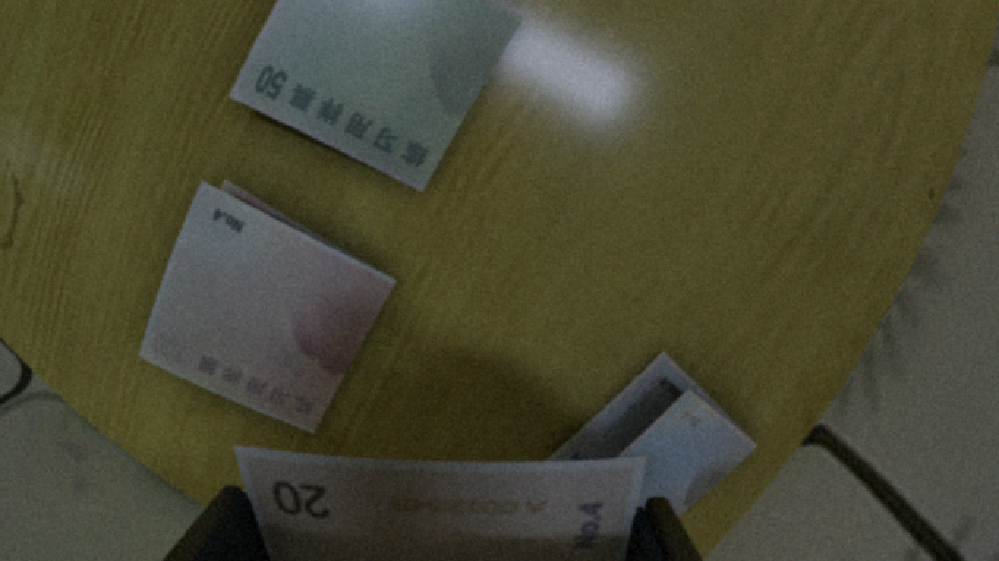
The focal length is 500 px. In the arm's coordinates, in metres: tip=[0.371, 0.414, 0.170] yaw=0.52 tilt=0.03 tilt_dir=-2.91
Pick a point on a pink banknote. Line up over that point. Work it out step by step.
Pink banknote: pixel (283, 347)
Going straight down, the gripper lands at: (472, 350)
Offset right in the image ≈ -0.068 m
Offset up in the image ≈ 0.003 m
Image right, in the arm's axes = (cos(yaw), sin(yaw)) = (cos(0.52), sin(0.52)) = (0.868, 0.497)
Image up, in the arm's axes = (-sin(yaw), cos(yaw)) = (-0.497, 0.868)
Move = offset right × image right + offset up × image up = -0.068 × (0.868, 0.497) + 0.003 × (-0.497, 0.868) = (-0.061, -0.031) m
New position = tip + move = (0.371, 0.414) + (-0.061, -0.031) = (0.310, 0.383) m
Distance to move = √((-0.061)² + (-0.031)²) = 0.068 m
Lined up before moving (within 0.02 m)? 0.068 ≥ 0.02, so no
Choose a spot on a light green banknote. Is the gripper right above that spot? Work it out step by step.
Light green banknote: pixel (388, 34)
Going straight down, the gripper lands at: (472, 350)
Offset right in the image ≈ -0.026 m
Offset up in the image ≈ 0.108 m
Image right, in the arm's axes = (cos(yaw), sin(yaw)) = (cos(0.52), sin(0.52)) = (0.868, 0.497)
Image up, in the arm's axes = (-sin(yaw), cos(yaw)) = (-0.497, 0.868)
Move = offset right × image right + offset up × image up = -0.026 × (0.868, 0.497) + 0.108 × (-0.497, 0.868) = (-0.076, 0.081) m
New position = tip + move = (0.371, 0.414) + (-0.076, 0.081) = (0.295, 0.495) m
Distance to move = √((-0.076)² + 0.081²) = 0.111 m
Lined up (within 0.02 m)? 0.111 ≥ 0.02, so no
